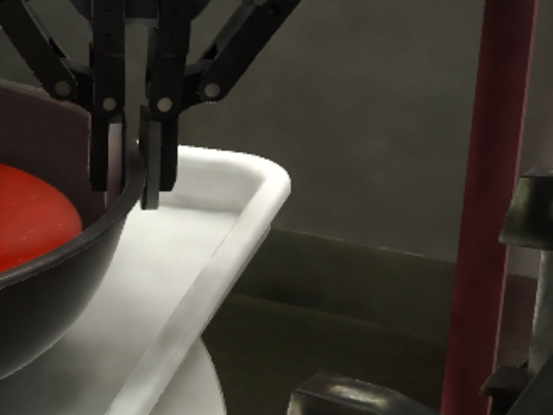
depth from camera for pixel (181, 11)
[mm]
805 millimeters
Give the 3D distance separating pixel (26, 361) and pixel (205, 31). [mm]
1851 millimeters
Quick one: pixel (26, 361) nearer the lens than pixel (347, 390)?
no
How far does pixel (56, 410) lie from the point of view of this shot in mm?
803 millimeters
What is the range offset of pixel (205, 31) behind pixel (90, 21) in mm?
1796 millimeters
